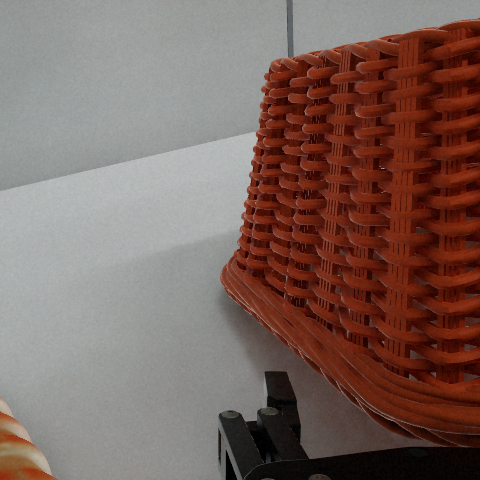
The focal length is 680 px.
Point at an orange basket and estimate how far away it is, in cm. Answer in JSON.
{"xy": [458, 166], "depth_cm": 16.8}
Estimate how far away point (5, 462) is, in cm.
20.3
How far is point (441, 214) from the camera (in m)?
0.169
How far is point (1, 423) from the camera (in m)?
0.221
